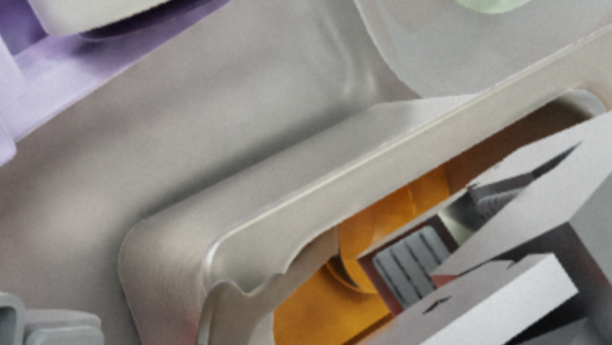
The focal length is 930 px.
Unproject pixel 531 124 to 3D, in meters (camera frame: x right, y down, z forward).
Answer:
(0.080, -0.017, 0.335)

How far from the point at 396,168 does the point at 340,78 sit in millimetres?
125

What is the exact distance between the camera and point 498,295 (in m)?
0.071

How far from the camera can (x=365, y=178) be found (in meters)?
0.240

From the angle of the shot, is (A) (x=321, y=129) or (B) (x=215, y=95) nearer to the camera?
(B) (x=215, y=95)

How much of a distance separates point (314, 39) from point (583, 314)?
0.282m

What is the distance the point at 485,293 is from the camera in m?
0.073

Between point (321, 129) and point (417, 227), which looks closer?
point (417, 227)

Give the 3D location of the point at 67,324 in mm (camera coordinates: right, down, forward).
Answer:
(-45, 29, 173)

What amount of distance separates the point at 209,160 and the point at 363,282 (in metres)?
0.071

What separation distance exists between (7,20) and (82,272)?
0.086 meters

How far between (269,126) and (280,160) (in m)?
0.025

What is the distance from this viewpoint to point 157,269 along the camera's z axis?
0.277 meters

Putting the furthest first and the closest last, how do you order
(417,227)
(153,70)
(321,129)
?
(321,129) → (153,70) → (417,227)

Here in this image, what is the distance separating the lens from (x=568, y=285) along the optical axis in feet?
0.235

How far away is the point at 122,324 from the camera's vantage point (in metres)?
0.313

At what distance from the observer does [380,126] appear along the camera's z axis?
327mm

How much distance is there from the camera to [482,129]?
0.874ft

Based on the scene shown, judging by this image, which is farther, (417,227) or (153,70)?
(153,70)

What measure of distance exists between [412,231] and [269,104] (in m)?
0.177

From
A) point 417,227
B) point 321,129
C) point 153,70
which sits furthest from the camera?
point 321,129

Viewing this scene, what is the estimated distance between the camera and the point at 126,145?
0.309 meters

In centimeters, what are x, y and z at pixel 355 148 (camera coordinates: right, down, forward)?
(1.6, -0.8, 30.6)
